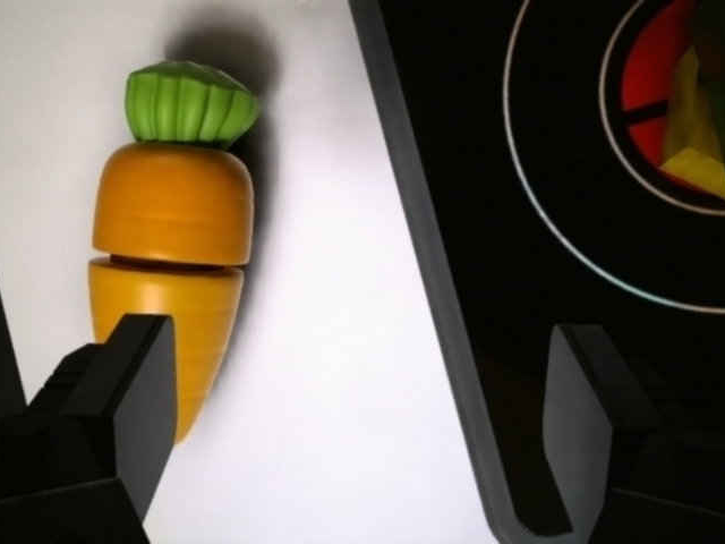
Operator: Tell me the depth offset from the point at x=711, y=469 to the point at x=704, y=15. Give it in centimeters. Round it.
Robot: Around 8 cm
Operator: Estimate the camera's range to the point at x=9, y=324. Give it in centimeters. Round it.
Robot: Around 27 cm
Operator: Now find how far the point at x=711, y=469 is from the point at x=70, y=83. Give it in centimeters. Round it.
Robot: Around 21 cm
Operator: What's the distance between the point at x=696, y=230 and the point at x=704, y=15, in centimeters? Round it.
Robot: Around 7 cm
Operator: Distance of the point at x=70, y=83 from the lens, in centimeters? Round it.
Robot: Around 27 cm
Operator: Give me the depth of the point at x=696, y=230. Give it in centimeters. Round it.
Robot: Around 24 cm
